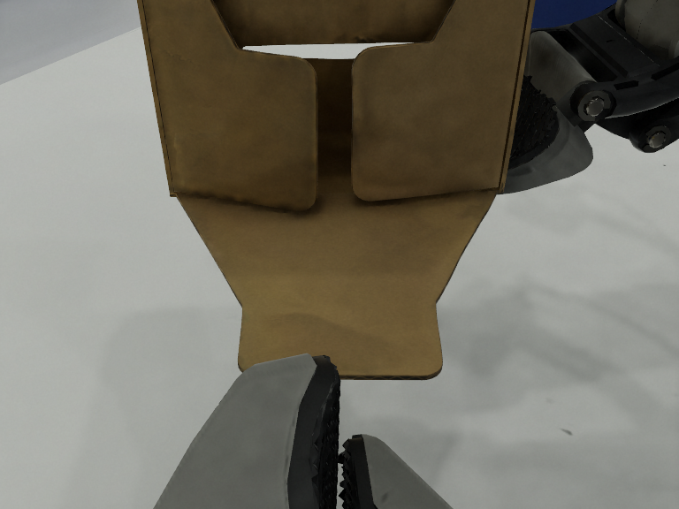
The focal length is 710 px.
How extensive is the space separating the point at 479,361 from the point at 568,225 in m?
0.12

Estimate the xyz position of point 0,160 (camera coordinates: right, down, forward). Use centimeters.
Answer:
(-21.2, -5.9, 44.5)

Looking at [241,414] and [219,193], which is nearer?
[241,414]

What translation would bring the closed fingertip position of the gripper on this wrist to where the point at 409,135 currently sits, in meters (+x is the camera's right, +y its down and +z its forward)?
(0.016, -0.054, 0.046)

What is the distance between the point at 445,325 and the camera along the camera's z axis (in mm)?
323

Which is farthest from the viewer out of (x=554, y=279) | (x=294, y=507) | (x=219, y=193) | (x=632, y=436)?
(x=554, y=279)

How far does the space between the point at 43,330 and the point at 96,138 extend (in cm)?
18.7

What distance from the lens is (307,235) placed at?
162 mm

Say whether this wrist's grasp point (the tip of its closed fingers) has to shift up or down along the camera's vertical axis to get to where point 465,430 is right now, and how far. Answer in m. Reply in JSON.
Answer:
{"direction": "down", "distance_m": 0.041}

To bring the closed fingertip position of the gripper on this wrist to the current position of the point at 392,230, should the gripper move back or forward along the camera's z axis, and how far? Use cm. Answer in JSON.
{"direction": "forward", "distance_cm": 4.9}

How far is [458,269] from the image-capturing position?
14.02 inches

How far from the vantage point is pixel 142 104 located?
0.51 m

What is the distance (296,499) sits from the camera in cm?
7.0

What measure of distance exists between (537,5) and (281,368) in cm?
106.3

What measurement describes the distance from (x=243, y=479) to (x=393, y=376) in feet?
0.20

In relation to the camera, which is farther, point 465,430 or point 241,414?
point 465,430

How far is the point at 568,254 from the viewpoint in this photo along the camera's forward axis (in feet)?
1.20

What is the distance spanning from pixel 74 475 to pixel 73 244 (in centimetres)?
15.0

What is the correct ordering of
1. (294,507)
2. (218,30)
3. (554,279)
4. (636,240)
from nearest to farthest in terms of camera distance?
(294,507) < (218,30) < (554,279) < (636,240)

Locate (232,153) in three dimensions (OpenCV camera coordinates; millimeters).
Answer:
(-25, -23, 163)

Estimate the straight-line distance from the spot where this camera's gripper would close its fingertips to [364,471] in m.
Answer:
0.02

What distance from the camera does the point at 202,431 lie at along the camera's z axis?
0.246ft

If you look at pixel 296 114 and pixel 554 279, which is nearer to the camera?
pixel 296 114

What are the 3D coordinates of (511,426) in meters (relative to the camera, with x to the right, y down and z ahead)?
(0.067, 0.067, 0.277)

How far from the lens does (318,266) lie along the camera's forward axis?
0.506ft

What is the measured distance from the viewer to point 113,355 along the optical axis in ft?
1.01

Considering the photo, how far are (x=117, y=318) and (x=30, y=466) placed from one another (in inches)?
3.22
